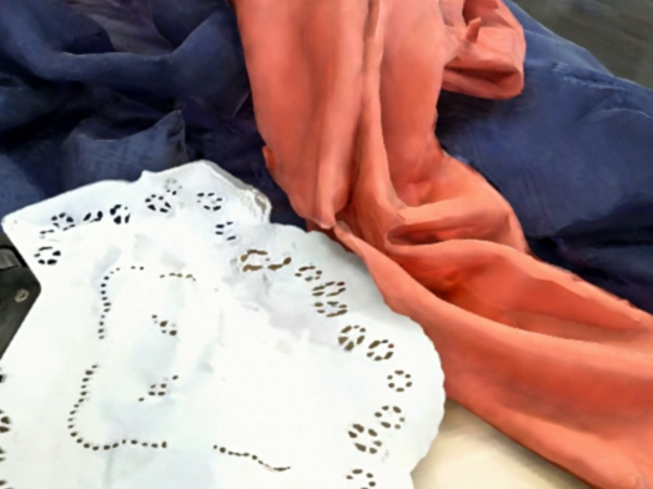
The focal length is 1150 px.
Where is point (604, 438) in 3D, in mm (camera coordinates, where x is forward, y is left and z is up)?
(559, -134, -93)

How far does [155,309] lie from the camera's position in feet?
1.70

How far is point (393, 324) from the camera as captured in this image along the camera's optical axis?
548mm

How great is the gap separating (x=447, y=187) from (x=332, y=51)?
102mm

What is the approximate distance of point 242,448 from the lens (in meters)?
0.48

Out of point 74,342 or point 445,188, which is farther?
point 445,188

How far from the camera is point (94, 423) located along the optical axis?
1.551ft

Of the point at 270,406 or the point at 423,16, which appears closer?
the point at 270,406

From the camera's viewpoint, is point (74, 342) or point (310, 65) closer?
point (74, 342)

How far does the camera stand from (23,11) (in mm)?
608

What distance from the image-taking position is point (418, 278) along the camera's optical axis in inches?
23.68

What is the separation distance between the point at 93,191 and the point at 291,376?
0.431 ft

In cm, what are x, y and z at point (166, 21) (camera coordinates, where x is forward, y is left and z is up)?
(63.4, 8.9, 12.4)

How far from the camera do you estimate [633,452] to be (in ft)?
1.82

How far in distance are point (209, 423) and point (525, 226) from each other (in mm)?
241

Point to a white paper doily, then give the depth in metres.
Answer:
(261, 392), 0.507 metres

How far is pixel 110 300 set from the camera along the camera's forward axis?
51.8 cm

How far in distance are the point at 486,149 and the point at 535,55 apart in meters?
0.11
